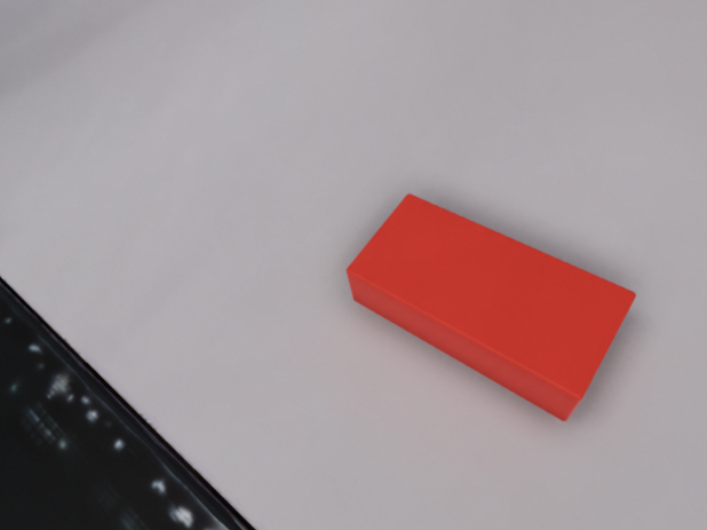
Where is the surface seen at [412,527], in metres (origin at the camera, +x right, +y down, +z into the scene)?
(0.011, 0.047, 0.095)

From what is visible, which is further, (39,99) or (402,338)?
(39,99)

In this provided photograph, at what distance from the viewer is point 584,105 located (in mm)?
146

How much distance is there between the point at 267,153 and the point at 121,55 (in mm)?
86

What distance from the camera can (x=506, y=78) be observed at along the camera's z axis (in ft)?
0.514

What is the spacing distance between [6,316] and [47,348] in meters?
0.018

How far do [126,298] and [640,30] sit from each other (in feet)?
0.545

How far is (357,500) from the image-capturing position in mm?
98

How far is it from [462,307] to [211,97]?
4.54 inches

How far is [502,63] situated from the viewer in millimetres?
160

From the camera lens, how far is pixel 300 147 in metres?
0.152

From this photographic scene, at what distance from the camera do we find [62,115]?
17.6 cm

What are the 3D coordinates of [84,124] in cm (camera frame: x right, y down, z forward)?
(-9.1, -4.7, 17.2)

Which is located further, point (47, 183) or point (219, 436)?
point (47, 183)

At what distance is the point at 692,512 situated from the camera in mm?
91

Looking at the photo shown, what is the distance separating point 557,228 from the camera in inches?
4.95

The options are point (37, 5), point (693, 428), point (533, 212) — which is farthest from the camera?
point (37, 5)
